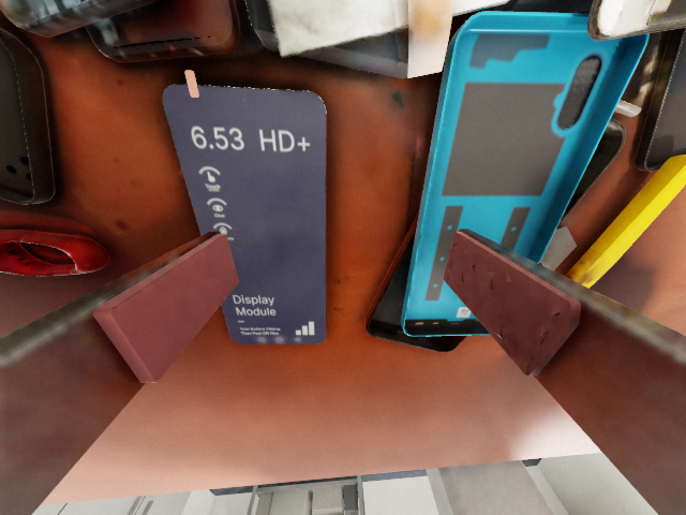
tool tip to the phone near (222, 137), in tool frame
Left: 5.7 centimeters; up: 4.4 centimeters; forward: 4.3 centimeters
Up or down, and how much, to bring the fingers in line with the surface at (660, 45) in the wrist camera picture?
Up: 8.3 centimeters
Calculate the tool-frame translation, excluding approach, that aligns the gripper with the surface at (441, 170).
Right: 5.2 centimeters; up: 3.0 centimeters
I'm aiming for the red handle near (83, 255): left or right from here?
Left
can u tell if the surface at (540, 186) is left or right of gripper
Right
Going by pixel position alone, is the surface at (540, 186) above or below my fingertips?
Above
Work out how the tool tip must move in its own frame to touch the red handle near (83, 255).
Left: 14.7 centimeters; down: 1.4 centimeters; forward: 3.5 centimeters
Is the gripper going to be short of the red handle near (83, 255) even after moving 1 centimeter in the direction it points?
Yes
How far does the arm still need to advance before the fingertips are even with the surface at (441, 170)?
About 4.1 centimeters
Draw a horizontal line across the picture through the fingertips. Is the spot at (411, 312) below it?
Yes
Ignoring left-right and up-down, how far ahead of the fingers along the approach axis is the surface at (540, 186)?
About 4.2 centimeters
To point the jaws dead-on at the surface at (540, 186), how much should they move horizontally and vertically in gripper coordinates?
Right: 10.9 centimeters; up: 2.2 centimeters
